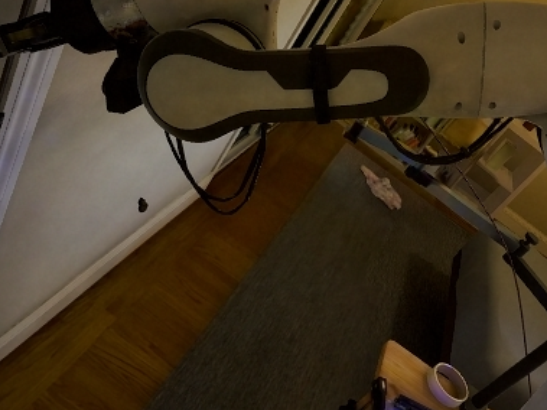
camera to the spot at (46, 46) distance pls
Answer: 0.62m.
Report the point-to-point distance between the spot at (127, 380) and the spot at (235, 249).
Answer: 0.78m.
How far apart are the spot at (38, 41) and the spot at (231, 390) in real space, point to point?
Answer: 1.42m.
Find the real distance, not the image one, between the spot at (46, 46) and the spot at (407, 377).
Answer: 0.83m.
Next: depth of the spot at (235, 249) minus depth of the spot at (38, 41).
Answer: 1.70m.
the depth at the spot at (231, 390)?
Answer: 1.77m.
